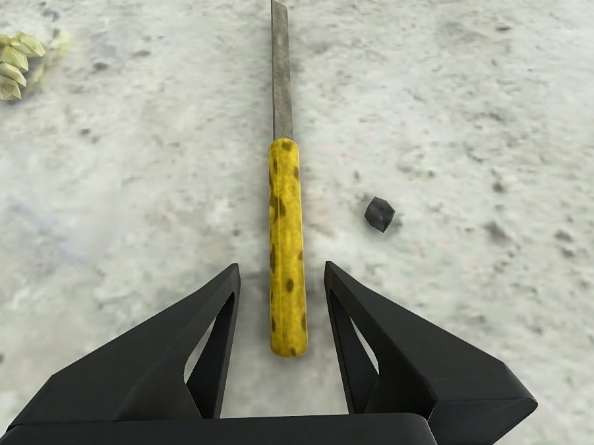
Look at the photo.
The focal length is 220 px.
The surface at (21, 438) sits 3.0 centimeters from the camera.
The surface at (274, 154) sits 12.0 centimeters from the camera.
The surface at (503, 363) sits 4.4 centimeters from the camera.
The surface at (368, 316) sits 6.1 centimeters from the camera.
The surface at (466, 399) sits 3.8 centimeters from the camera.
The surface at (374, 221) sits 12.4 centimeters from the camera.
